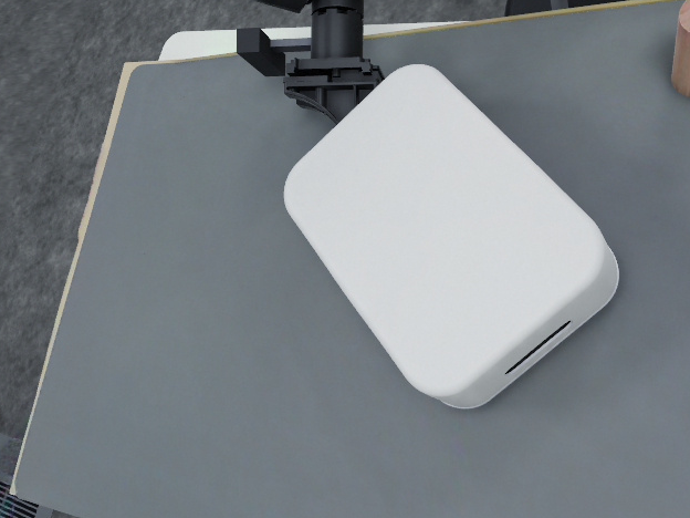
distance from the point at 138,115 to the white box near 420,220 (meters) = 0.544
the point at 195,484 / the point at 631,241 distance (meters) = 0.514
camera range to the white box near 420,220 (meters) = 0.507
the point at 631,241 depth (from camera) (meters) = 0.531
depth separation the point at 595,72 to the point at 138,115 (meters) = 0.276
distance from camera to the point at 195,484 (meters) = 0.648
